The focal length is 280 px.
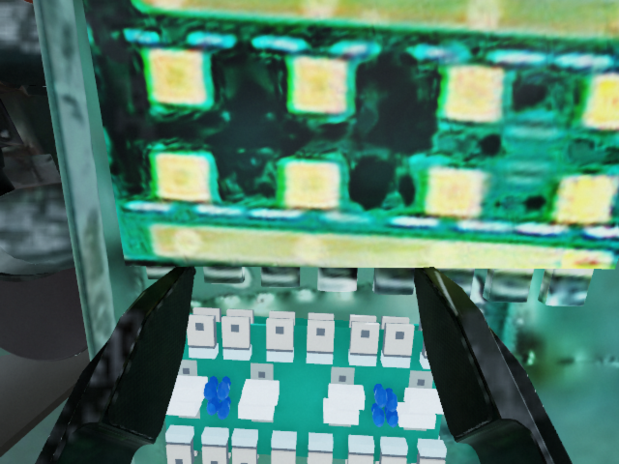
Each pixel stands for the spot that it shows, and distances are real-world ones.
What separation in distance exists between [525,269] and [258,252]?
0.323ft

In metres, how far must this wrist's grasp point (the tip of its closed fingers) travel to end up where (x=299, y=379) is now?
0.09

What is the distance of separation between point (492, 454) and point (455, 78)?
0.10 metres

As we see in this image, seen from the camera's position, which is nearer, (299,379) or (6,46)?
(299,379)

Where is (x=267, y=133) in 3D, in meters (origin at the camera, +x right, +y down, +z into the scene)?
(-0.014, -0.032, 0.089)

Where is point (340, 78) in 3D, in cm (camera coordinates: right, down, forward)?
(1.0, -4.7, 8.5)

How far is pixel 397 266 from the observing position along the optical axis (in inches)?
3.92

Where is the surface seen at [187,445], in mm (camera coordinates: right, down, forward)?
(-74, 129, 168)

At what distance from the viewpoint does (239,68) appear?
0.09 meters

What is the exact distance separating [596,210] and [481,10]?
0.07 meters

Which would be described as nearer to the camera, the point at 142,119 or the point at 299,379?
the point at 142,119

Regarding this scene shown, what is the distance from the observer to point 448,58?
0.274 ft

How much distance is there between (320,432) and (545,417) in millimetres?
140

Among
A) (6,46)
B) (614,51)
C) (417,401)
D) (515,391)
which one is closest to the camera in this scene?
(515,391)

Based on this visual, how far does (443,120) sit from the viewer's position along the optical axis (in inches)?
3.45

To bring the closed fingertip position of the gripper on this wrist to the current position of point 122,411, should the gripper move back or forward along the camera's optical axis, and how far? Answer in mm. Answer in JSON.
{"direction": "back", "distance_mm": 42}

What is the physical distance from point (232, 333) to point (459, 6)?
164 millimetres

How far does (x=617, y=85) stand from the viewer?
0.277 ft

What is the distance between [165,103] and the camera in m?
0.09

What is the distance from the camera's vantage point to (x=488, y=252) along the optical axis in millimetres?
98

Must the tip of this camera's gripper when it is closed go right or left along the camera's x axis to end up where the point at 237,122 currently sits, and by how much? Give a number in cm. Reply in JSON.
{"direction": "left", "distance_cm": 2.1}

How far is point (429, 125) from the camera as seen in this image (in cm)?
8.8

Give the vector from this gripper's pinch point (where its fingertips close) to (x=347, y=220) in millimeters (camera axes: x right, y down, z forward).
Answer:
(15, -17, -12)

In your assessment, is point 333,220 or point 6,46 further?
point 6,46

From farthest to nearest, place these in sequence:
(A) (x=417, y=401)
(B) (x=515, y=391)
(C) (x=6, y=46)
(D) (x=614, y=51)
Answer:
(C) (x=6, y=46) > (A) (x=417, y=401) > (D) (x=614, y=51) > (B) (x=515, y=391)

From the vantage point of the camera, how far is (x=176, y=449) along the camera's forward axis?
0.550ft
